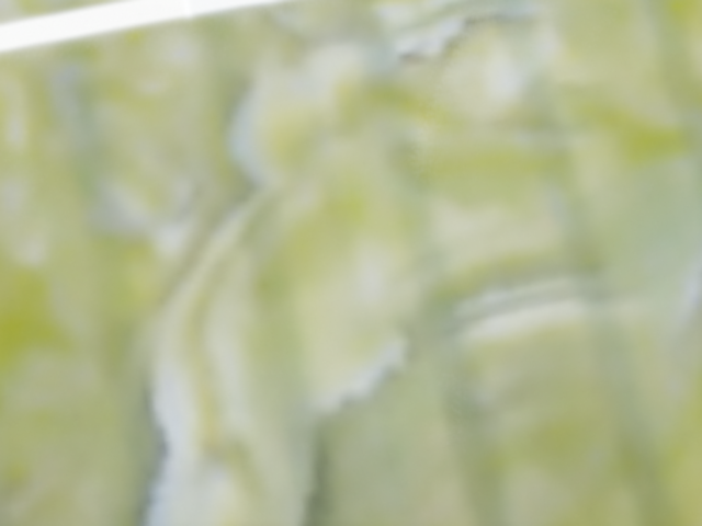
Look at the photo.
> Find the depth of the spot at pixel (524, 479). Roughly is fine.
18 cm
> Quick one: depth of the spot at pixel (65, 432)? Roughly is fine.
18 cm
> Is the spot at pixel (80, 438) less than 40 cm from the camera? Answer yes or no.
Yes
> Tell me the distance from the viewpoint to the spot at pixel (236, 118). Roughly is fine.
19 cm
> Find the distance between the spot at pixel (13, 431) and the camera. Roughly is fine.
18 cm
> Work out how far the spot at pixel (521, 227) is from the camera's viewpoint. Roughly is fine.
19 cm
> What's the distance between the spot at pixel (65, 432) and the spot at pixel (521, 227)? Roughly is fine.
13 cm
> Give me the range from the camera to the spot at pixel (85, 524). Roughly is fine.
17 cm
